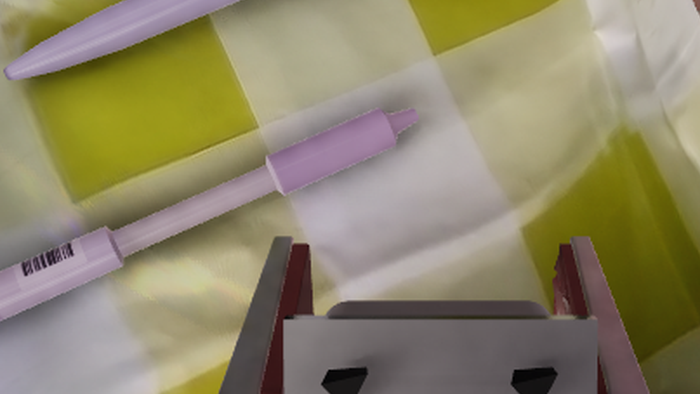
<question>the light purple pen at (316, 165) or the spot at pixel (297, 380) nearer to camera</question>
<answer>spot at pixel (297, 380)</answer>
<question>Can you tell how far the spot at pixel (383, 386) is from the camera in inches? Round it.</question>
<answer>3</answer>
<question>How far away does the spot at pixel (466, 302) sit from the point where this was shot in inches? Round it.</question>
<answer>4</answer>
